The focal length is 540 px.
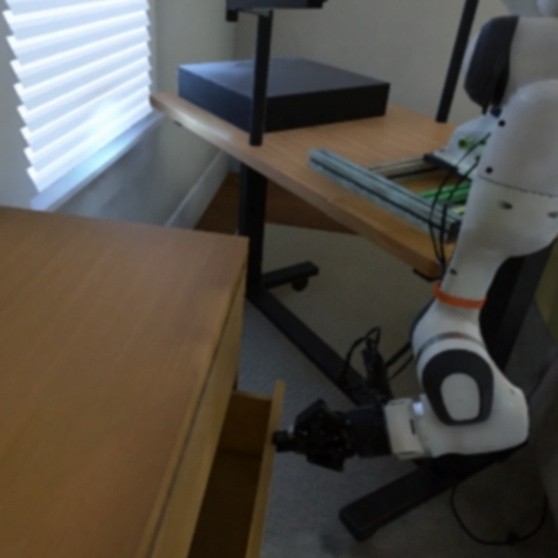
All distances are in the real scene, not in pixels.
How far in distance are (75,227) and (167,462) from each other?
484 millimetres

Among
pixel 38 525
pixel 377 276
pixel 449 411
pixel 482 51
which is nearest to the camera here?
pixel 38 525

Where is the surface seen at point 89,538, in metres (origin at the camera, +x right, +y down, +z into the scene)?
(-0.147, 0.200, 0.400)

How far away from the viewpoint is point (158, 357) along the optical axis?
23.04 inches

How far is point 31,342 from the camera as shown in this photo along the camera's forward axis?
582mm

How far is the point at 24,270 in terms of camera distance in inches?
27.68

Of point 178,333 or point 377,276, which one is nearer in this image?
point 178,333

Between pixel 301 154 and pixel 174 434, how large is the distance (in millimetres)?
868

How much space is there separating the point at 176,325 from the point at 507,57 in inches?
19.45

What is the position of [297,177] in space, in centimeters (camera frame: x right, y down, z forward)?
(3.4, -20.8, 111.0)

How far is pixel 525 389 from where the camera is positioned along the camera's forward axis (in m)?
1.39

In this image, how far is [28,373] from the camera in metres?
0.54

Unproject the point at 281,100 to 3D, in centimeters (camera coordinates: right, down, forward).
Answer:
(0.1, -43.9, 132.9)

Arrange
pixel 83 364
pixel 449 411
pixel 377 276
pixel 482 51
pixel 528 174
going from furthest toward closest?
pixel 377 276 > pixel 449 411 > pixel 482 51 > pixel 528 174 > pixel 83 364

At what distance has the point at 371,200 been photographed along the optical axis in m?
1.02

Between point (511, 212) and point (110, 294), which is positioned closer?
point (511, 212)

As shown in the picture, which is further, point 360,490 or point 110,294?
point 360,490

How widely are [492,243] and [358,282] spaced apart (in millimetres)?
1695

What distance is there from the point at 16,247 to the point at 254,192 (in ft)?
3.79

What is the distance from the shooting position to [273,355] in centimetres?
186.8

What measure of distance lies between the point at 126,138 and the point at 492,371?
4.096ft

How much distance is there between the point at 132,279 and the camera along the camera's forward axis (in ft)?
2.33

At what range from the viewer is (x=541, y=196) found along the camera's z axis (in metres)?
0.61
